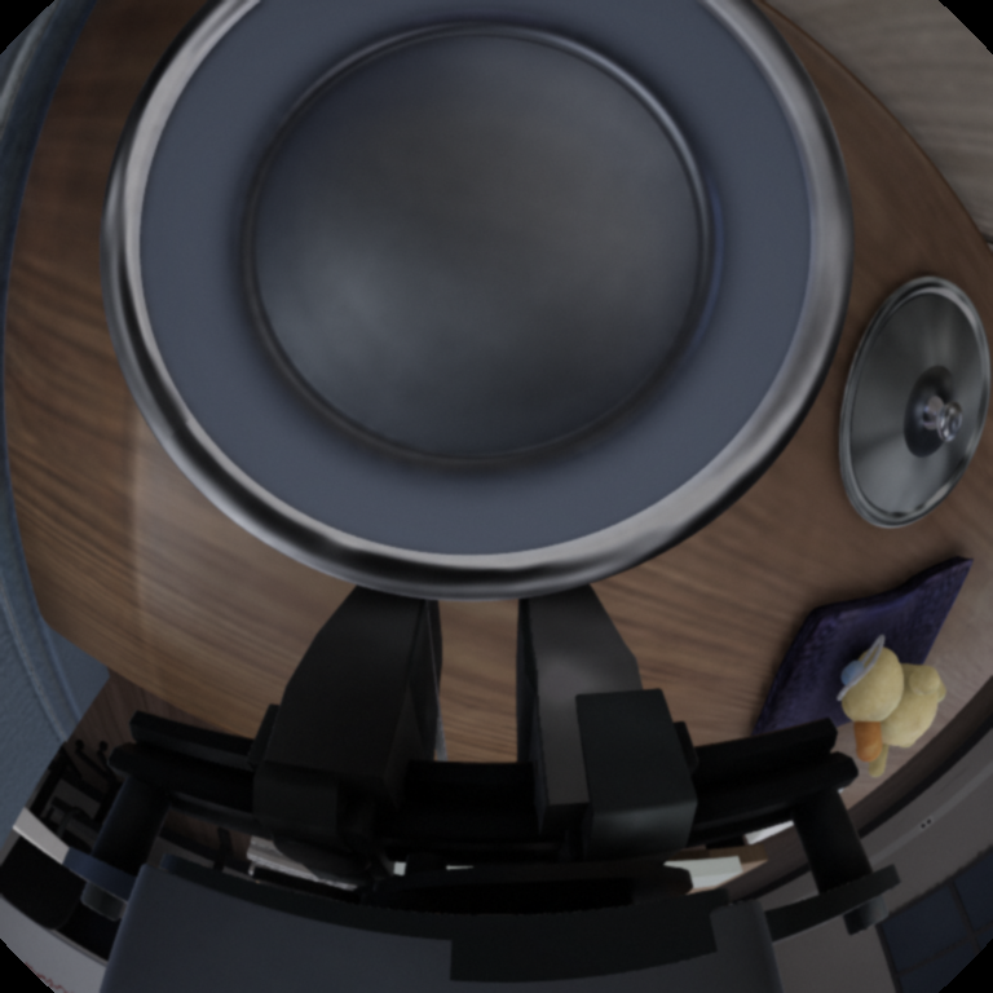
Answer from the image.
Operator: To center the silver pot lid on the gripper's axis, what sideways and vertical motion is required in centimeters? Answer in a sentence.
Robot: The move is 13.9 cm right and 2.4 cm up.
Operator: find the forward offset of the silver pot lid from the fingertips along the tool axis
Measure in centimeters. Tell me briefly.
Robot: Approximately 3.7 cm.
